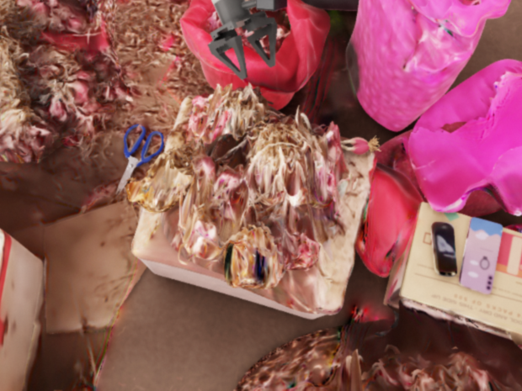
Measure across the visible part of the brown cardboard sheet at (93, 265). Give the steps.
Real span: about 30.2 cm
Edges: (89, 212), (99, 329)
Apparent span = sqrt((99 - 89)^2 + (329 - 212)^2) = 117 px
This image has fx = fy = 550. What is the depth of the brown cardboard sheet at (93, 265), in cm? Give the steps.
Depth = focal length * real span / apparent span = 550 * 30.2 / 117 = 142.0 cm
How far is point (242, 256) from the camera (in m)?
0.99
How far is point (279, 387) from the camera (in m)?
1.20
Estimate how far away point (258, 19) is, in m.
1.03
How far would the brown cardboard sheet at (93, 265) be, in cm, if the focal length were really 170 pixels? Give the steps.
Depth = focal length * real span / apparent span = 170 * 30.2 / 117 = 43.9 cm
